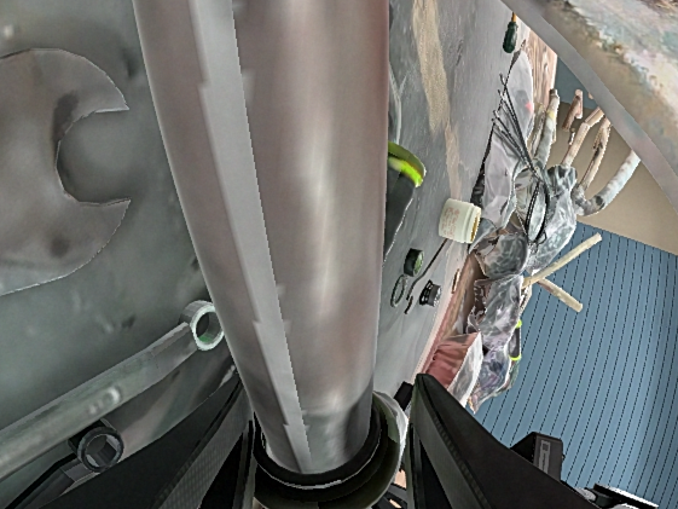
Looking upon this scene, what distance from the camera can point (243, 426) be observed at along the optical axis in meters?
0.080

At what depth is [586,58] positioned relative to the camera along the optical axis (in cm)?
19.0

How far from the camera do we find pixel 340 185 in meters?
0.037

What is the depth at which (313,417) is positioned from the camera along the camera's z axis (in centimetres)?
6.1

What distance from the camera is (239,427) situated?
7.7 centimetres

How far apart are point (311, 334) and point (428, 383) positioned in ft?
0.165

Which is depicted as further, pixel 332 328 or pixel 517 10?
pixel 517 10

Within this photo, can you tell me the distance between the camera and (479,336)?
80.0cm

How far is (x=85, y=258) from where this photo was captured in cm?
10.6

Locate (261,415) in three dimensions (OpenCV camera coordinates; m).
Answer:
(-0.014, 0.029, 0.067)

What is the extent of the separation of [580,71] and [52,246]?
11.15 inches

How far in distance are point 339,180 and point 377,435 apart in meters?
0.070

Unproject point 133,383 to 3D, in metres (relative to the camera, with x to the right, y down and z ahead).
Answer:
(-0.073, 0.046, 0.123)

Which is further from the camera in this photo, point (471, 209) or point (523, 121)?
point (523, 121)

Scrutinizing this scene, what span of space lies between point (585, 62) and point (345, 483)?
0.254 m

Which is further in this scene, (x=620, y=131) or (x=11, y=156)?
(x=620, y=131)

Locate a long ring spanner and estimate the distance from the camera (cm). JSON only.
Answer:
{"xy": [183, 339], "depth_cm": 14.5}

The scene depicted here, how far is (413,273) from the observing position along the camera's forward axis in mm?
420
